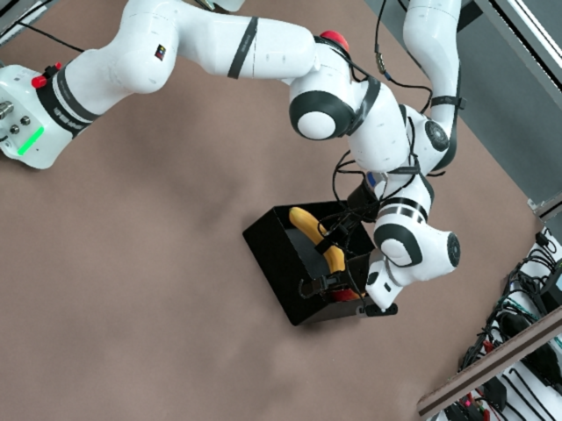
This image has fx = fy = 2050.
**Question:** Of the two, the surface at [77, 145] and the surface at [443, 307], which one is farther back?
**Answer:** surface at [443, 307]

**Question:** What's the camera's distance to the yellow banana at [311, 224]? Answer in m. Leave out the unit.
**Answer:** 4.28

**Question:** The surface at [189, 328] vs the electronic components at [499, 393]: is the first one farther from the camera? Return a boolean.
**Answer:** False

